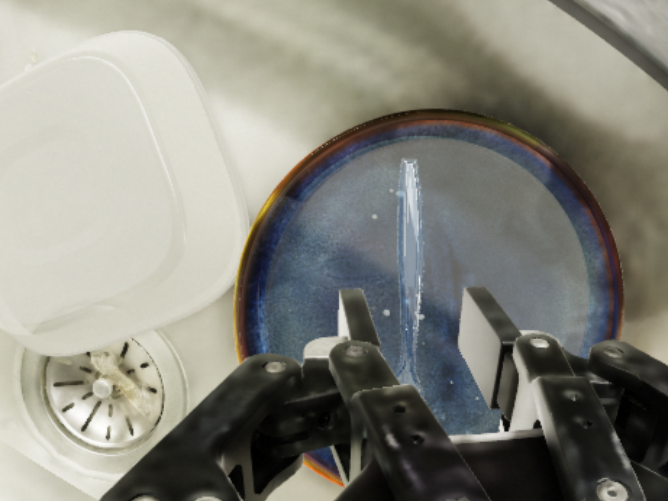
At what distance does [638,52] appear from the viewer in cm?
16.9

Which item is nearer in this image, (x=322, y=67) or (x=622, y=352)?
(x=622, y=352)

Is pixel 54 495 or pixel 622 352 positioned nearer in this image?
pixel 622 352

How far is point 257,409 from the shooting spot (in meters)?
0.10

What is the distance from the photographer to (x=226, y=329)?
314mm

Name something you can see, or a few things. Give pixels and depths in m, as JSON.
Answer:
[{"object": "translucent plastic food tub", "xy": [96, 187], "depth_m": 0.251}]

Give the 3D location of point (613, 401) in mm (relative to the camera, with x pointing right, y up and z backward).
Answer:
(70, -36, -122)

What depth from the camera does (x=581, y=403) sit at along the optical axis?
0.312ft

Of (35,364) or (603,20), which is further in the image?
(35,364)

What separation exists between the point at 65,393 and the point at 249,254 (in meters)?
0.17

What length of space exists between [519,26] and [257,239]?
163 millimetres

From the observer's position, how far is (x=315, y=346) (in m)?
0.14

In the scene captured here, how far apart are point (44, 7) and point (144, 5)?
6.8cm

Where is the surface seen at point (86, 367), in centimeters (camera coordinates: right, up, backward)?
(-16.3, -7.6, -33.2)

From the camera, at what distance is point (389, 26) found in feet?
0.93

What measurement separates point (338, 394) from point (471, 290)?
6.5 centimetres

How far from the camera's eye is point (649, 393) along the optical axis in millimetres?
109

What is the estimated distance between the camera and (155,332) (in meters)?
0.32
